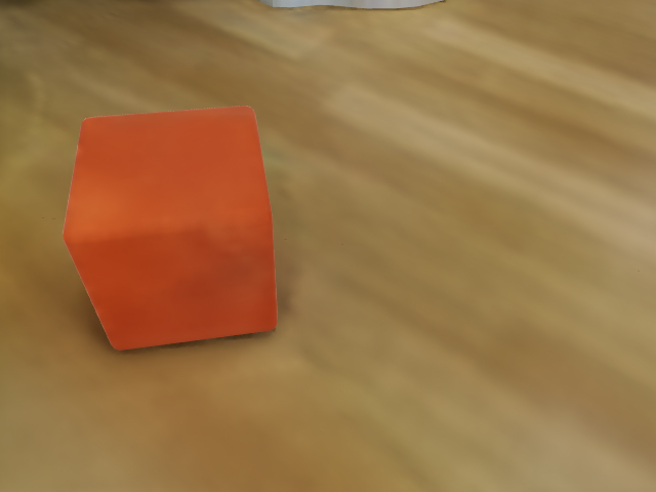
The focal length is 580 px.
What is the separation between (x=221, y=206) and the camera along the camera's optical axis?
14.3cm

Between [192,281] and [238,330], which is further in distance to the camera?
[238,330]

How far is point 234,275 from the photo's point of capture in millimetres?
156

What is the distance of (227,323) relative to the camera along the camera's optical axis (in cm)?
17.2

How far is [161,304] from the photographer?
6.30 inches

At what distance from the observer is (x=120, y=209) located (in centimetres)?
14.1

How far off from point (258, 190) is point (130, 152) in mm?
38

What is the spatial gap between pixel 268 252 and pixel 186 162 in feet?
0.11

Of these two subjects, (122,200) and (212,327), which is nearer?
(122,200)

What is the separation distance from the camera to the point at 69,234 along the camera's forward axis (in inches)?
5.37

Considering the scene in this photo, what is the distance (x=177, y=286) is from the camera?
15.5cm

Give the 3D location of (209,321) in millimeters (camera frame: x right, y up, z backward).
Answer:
(-35, -22, -170)

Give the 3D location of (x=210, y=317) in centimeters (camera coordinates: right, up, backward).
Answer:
(-3.4, -2.1, -16.8)

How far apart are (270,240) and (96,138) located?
5.7cm

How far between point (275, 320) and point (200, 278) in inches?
1.26

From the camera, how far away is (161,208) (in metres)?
0.14

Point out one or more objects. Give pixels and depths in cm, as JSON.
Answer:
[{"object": "orange block", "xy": [138, 237], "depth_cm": 13.9}]
